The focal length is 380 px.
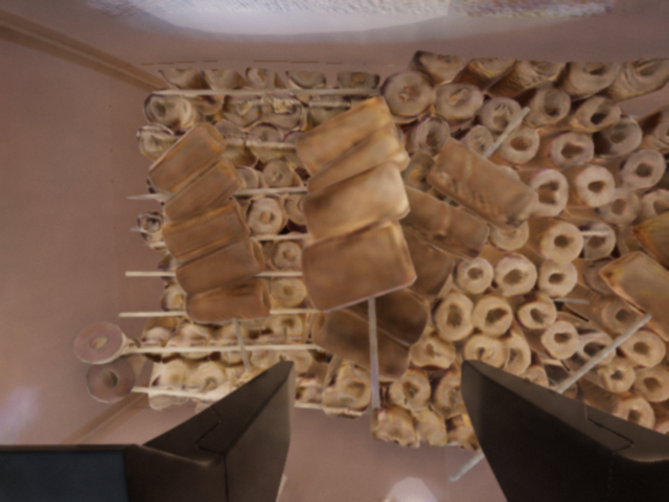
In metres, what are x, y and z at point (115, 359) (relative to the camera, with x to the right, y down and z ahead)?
(-0.108, 0.053, 0.185)

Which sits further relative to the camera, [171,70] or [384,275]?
[171,70]

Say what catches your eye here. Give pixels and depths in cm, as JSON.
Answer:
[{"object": "skewer", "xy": [202, 177], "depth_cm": 17.5}]

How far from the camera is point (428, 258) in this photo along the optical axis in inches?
5.93

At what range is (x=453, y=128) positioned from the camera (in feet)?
0.581

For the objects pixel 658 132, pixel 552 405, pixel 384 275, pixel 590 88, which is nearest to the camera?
pixel 552 405

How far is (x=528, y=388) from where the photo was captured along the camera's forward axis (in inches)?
3.19

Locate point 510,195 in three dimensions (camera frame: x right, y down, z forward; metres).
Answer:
(0.066, -0.021, 0.140)

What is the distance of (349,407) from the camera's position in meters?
0.181

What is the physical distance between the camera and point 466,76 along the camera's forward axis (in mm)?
166

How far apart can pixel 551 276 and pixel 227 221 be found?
0.521 feet

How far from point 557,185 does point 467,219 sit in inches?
1.87

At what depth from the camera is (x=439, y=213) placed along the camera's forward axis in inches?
5.80

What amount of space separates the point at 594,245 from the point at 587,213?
1.7 centimetres

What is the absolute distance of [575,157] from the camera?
0.552 feet

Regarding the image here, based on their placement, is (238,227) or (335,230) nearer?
(335,230)

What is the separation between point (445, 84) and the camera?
0.520ft

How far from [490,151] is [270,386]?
12.8 centimetres
